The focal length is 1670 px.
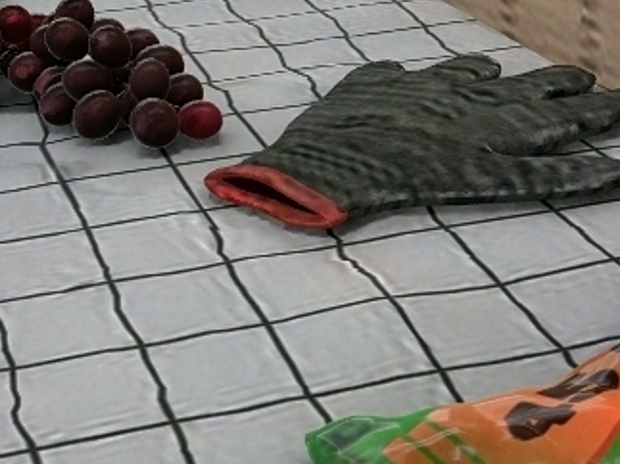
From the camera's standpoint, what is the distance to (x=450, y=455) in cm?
37.5

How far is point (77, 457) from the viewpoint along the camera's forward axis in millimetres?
431

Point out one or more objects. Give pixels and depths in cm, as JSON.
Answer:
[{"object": "grey knitted glove", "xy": [430, 146], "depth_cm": 58.8}]

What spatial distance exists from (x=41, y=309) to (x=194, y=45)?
0.273 meters

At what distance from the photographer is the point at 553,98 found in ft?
2.136

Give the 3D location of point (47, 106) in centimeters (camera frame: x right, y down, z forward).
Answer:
(-10.3, -4.9, 65.6)

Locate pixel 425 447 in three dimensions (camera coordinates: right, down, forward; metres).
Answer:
(0.026, 0.049, 0.380)

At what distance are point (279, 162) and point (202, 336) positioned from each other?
0.358 feet

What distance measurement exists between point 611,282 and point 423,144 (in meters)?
0.108

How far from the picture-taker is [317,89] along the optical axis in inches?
27.33

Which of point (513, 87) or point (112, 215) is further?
point (513, 87)

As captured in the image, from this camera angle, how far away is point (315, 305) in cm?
50.2

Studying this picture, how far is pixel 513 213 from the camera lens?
22.10 inches

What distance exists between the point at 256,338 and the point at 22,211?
0.137 meters

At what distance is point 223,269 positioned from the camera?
533 mm

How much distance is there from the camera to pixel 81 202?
0.592 metres
